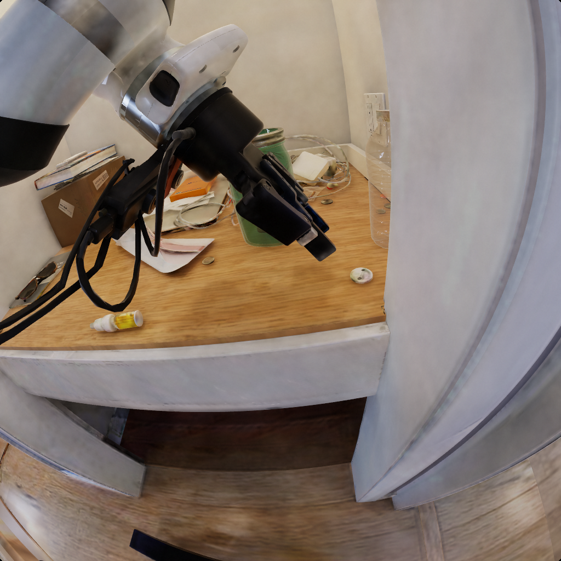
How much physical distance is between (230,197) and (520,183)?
17.18 inches

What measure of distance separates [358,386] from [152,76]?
38.3 cm

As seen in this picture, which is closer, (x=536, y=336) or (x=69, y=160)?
(x=536, y=336)

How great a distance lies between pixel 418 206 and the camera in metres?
0.156

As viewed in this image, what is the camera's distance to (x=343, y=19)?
0.432m

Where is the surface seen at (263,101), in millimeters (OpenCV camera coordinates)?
(-47, -490, 635)

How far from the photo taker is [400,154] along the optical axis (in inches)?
6.47

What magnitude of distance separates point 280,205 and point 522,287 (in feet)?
0.515

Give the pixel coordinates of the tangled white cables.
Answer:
(348, 172)

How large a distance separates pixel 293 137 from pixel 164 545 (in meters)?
1.214

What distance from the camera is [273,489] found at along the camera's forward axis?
701 mm

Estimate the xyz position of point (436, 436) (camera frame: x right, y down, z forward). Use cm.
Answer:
(14.1, 14.0, 18.9)

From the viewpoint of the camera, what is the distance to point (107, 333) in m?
0.313

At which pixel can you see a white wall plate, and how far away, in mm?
(381, 101), 414 mm

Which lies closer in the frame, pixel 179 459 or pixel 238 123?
pixel 238 123

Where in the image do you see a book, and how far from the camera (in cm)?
(70, 173), 49.6 cm

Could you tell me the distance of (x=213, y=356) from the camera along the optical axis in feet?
0.902

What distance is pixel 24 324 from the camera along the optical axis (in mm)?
113

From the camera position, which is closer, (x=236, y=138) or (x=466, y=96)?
(x=466, y=96)

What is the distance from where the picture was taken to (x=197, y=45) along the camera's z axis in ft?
0.374
